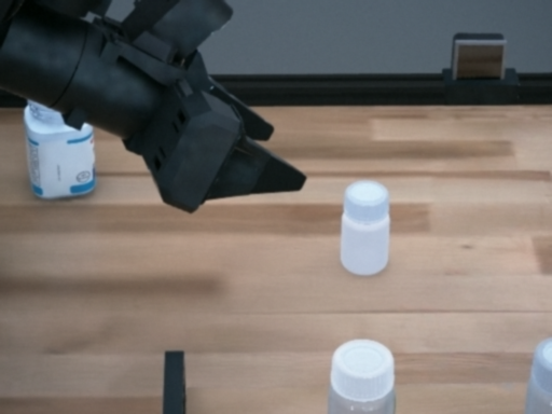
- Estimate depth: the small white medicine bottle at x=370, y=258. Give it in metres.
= 1.34
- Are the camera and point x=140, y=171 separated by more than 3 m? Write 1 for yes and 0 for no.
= 0
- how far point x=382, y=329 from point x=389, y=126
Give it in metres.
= 0.26
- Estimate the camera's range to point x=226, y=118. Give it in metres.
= 1.08
